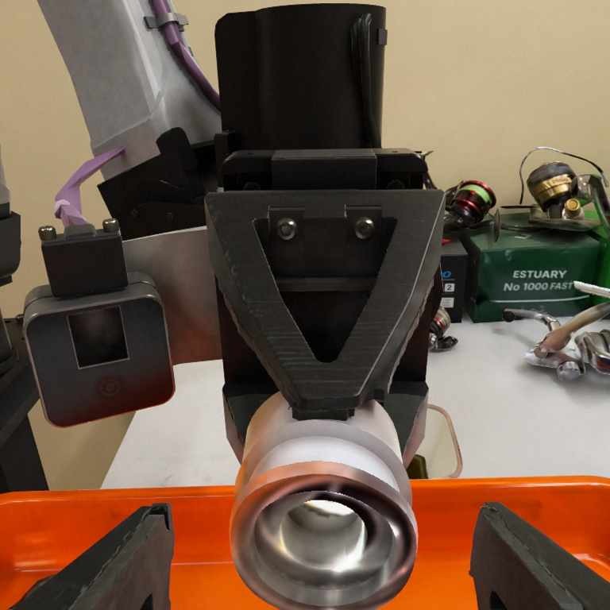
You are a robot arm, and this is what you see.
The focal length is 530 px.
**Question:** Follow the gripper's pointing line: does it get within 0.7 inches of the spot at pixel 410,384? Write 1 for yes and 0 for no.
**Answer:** 0

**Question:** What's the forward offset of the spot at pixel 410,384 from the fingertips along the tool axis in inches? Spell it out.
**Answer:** three inches

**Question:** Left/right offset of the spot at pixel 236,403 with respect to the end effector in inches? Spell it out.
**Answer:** one inch left

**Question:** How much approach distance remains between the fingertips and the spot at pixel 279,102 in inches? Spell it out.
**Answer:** seven inches

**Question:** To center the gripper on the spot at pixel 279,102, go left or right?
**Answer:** left

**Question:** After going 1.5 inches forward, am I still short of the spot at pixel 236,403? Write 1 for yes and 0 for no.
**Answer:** 1

